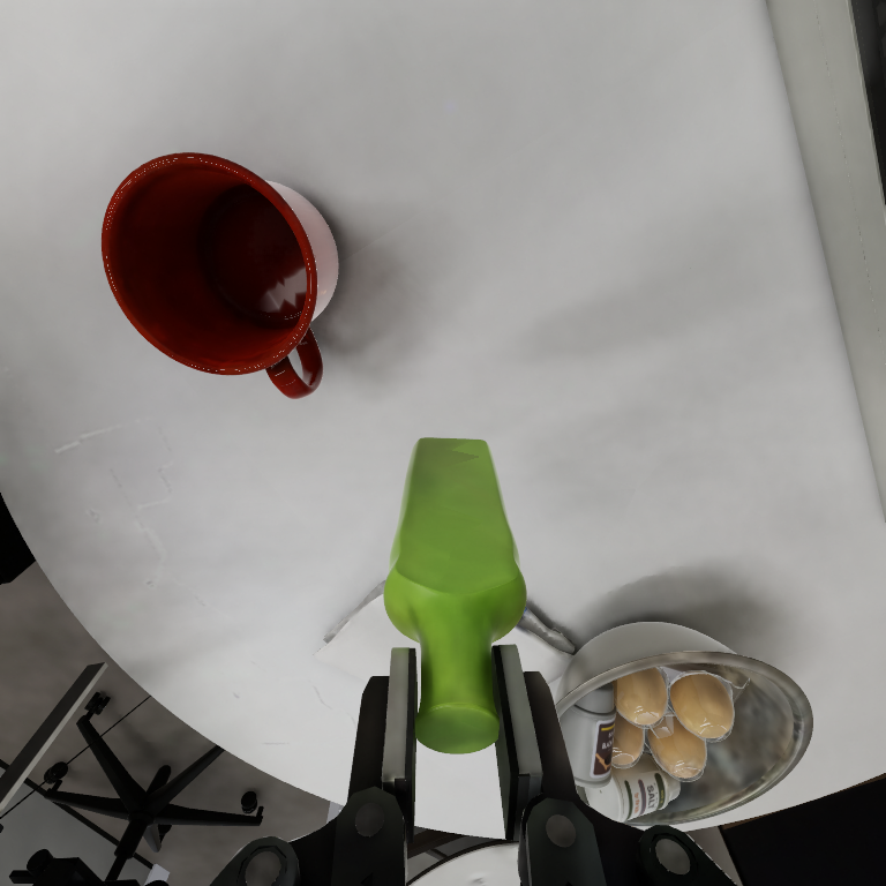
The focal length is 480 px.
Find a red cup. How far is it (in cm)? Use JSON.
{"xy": [196, 260], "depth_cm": 27.4}
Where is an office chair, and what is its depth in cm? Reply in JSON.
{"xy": [144, 810], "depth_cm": 149.6}
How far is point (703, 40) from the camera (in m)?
0.240
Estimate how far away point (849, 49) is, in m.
0.207
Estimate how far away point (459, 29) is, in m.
0.238
